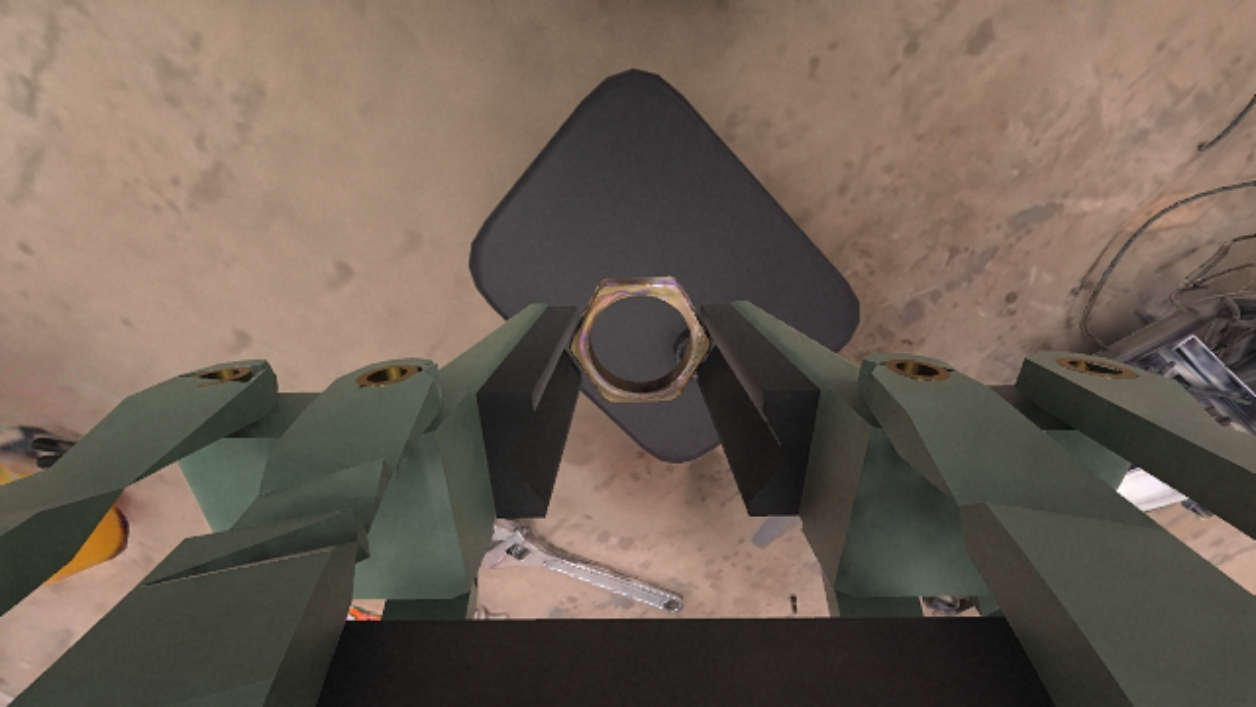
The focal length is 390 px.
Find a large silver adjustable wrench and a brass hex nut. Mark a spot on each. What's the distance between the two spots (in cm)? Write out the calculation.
Large silver adjustable wrench: pixel (519, 548), depth ≈ 57.0 cm
Brass hex nut: pixel (680, 301), depth ≈ 9.1 cm
Gap in the image plane ≈ 34.6 cm
Depth gap = 57.0 − 9.1 = 47.9 cm
Straight-line distance = √(gap in the image plane² + depth gap²) = √(34.6² + 47.9²) = 59.1 cm
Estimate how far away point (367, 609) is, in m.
0.65
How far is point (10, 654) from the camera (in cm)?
70.0
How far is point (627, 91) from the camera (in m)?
0.20
